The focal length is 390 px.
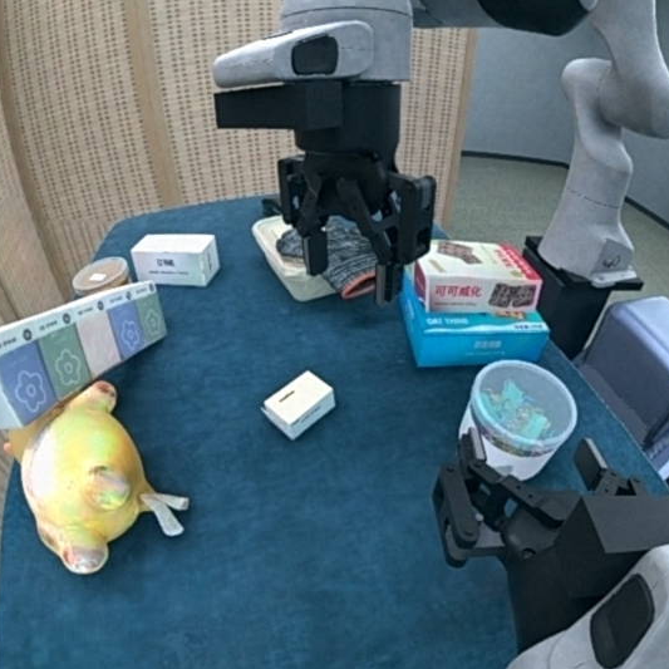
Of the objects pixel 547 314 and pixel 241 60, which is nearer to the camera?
pixel 241 60

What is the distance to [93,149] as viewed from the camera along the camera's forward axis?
93.7cm

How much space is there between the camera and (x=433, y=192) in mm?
239

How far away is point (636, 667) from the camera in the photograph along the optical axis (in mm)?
57

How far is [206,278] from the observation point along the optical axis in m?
0.56

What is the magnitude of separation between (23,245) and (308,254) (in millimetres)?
1055

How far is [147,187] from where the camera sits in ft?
3.47

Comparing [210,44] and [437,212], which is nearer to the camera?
[210,44]

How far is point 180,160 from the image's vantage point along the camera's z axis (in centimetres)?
103.3

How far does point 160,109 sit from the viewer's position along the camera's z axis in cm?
90.8

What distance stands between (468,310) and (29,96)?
1324mm

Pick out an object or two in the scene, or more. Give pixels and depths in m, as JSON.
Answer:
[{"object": "small white box", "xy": [301, 408], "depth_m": 0.359}, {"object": "colourful tissue pack", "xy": [44, 365], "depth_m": 0.265}, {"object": "yellow plush pig", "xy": [63, 452], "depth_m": 0.227}, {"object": "blue cookie box", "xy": [460, 343], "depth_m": 0.416}]

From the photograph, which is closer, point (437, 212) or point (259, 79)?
point (259, 79)

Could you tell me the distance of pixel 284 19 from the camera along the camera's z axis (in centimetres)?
18.7

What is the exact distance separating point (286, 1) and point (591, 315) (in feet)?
2.41

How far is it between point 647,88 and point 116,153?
1.26 m

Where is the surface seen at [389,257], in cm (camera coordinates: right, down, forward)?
(3.8, -5.4, 26.7)

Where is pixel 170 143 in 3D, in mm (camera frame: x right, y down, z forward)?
(-490, -559, 989)
